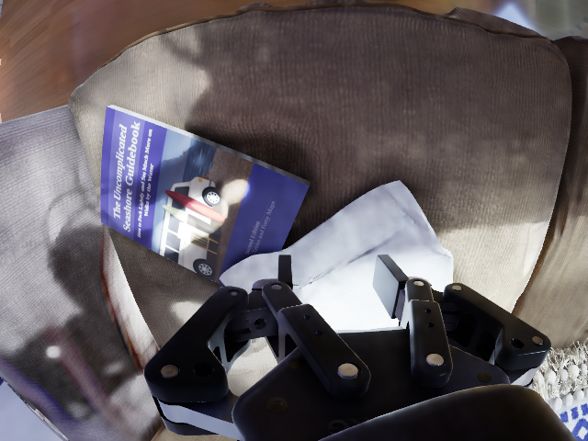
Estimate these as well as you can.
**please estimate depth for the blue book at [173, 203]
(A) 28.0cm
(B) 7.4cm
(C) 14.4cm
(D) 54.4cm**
(A) 28.0cm

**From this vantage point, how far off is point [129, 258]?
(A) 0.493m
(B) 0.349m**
(B) 0.349m

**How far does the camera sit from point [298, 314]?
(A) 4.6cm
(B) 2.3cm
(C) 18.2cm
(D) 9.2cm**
(D) 9.2cm

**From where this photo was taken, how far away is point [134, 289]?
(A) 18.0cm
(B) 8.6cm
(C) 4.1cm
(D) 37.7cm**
(D) 37.7cm

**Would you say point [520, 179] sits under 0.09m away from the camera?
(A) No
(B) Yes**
(A) No

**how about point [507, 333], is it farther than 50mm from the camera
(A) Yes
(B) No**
(A) Yes

